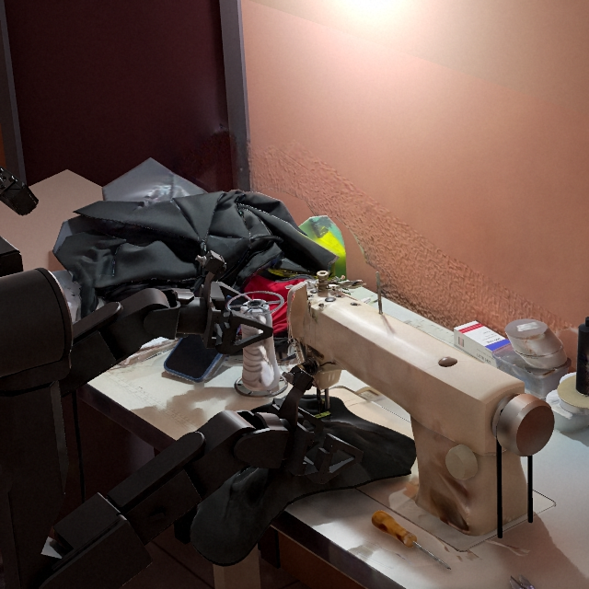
Farther one, the sewing machine handwheel near (521, 426) or the translucent plastic container near (528, 344)?
Answer: The translucent plastic container is more distant.
Camera-to-cream sewing machine near (439, 410) range? Measure in feet.
Answer: Approximately 8.6 feet.
How far away does the cream thread stand near (568, 385) sit from the point where this was shot? Measure in feet.
Answer: It's roughly 9.3 feet from the lens.
